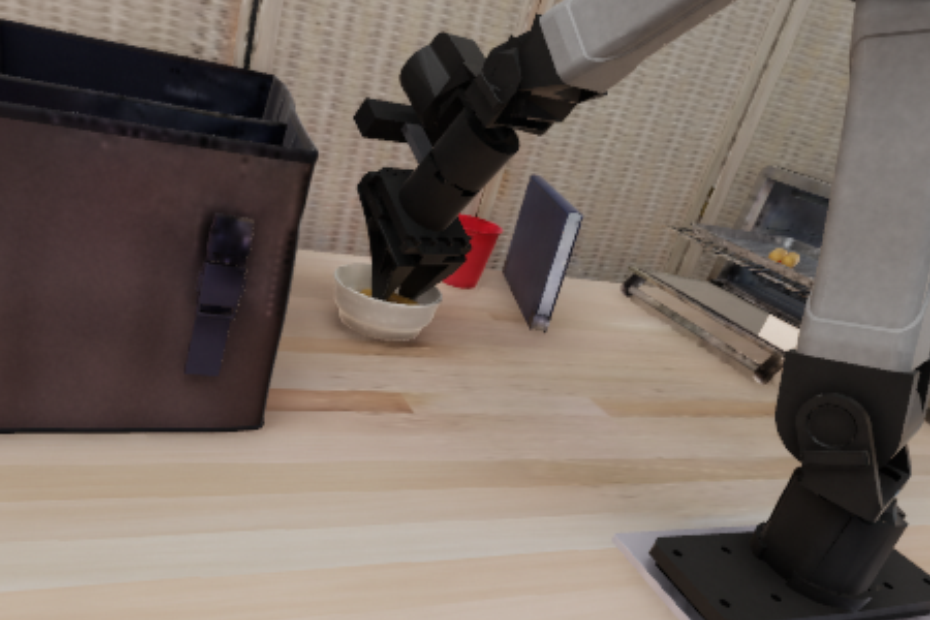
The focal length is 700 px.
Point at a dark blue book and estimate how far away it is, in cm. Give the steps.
Pixel: (542, 211)
Opposite edges: (522, 313), (557, 192)
Size in pixels = sqrt((557 - 522)^2 + (313 - 192)^2) = 126 px
True size ≈ 14.9 cm
Depth = focal length * true size / size in pixels = 700 * 14.9 / 126 = 82.8 cm
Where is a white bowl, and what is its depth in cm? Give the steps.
Pixel: (385, 317)
Opposite edges: (334, 289), (430, 320)
Size in pixels = sqrt((430 - 334)^2 + (320 - 289)^2) = 101 px
True size ≈ 9.8 cm
Depth = focal length * true size / size in pixels = 700 * 9.8 / 101 = 67.9 cm
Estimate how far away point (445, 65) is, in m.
0.59
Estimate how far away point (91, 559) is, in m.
0.36
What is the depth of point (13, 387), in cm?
42.1
